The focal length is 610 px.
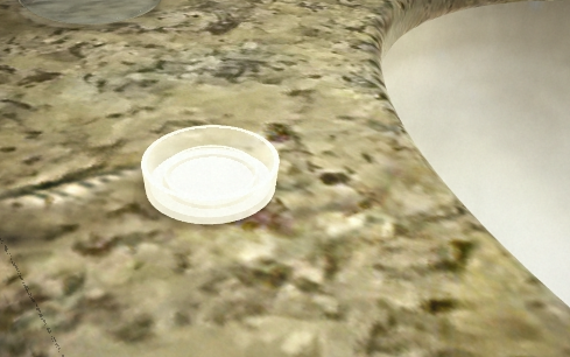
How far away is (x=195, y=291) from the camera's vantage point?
0.385ft

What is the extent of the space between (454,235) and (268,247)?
0.138 ft

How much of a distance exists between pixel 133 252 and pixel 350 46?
130 millimetres

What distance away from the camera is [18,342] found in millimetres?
106

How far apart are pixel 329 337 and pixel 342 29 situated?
0.507 ft

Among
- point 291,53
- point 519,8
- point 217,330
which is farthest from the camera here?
point 519,8

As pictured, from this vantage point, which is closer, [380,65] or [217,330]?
[217,330]

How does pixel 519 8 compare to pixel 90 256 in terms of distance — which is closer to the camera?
pixel 90 256

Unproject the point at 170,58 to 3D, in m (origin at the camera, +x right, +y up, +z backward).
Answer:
(-0.039, 0.041, -0.206)

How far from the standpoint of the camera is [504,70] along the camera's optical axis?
373mm

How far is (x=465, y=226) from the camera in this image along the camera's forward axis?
13.9cm

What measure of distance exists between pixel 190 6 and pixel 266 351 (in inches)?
7.03

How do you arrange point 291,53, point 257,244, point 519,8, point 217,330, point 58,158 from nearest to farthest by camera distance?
point 217,330 < point 257,244 < point 58,158 < point 291,53 < point 519,8

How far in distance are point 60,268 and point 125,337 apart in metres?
0.023

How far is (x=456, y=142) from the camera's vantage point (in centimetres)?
35.2

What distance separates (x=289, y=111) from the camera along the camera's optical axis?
0.590ft

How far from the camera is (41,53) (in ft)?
0.668

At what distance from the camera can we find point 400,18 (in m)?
0.273

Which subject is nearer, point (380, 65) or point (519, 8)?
point (380, 65)

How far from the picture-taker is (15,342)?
0.347 ft

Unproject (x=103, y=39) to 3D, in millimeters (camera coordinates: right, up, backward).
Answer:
(-65, 50, -216)

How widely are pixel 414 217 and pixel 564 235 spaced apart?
0.253 m

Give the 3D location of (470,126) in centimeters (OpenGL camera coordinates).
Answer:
(10.9, 3.1, -36.2)
